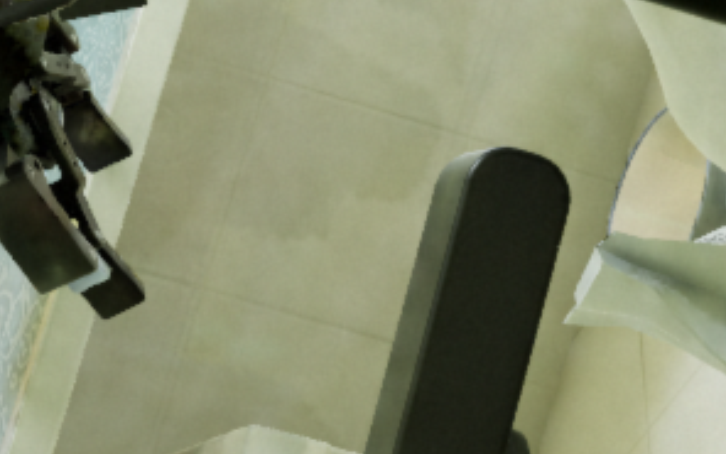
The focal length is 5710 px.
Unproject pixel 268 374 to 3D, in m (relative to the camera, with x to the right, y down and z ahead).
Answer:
(-0.047, 0.073, 2.838)

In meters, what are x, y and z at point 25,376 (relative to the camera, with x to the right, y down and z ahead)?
(-0.147, 0.065, 2.495)

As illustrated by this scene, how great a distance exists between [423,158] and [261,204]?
0.287ft

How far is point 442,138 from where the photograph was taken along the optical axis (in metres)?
2.85

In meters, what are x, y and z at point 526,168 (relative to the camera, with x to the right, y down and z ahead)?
(0.042, -0.015, 1.482)

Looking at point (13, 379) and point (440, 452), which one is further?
point (13, 379)

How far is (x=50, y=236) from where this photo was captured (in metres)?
2.31

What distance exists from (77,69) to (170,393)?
1.428ft

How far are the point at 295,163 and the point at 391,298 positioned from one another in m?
0.09

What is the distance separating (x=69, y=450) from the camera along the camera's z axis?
2807 millimetres

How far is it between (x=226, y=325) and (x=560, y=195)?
135.0 centimetres

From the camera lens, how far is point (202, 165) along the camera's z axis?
110.82 inches

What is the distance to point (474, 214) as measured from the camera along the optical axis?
1478 millimetres

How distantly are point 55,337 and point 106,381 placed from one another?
0.32m

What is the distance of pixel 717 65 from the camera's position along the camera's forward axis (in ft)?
6.00

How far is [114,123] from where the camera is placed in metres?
2.44

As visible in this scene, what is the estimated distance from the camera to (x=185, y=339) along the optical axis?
2.82m

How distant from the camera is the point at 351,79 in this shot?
2.84 m

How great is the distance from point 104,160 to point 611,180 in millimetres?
503
